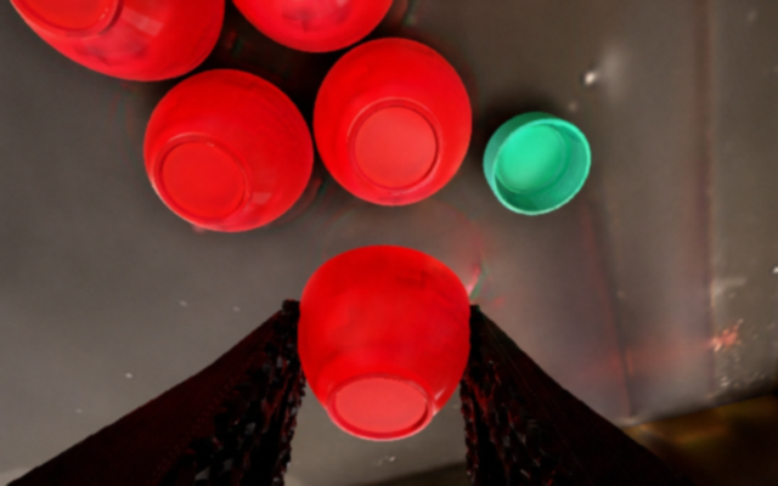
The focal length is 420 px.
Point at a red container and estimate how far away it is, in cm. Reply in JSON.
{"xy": [356, 342], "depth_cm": 7.7}
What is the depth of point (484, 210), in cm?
12.5
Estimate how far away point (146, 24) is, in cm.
8.2
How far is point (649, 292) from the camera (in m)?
0.14
